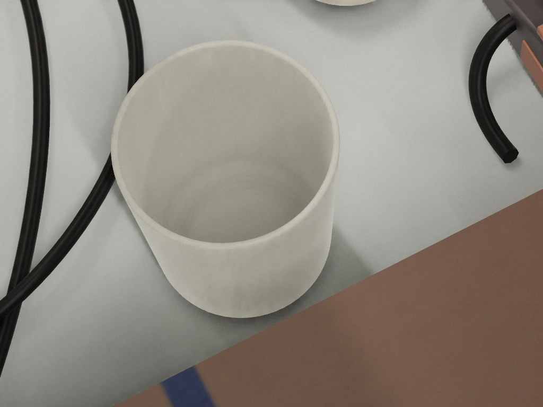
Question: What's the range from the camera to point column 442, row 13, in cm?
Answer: 62.5

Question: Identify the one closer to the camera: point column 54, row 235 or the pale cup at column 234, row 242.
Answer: pale cup at column 234, row 242

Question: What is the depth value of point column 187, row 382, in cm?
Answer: 49.9

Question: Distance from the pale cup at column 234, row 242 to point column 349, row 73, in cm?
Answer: 12.4

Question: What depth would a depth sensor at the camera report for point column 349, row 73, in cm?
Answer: 61.8

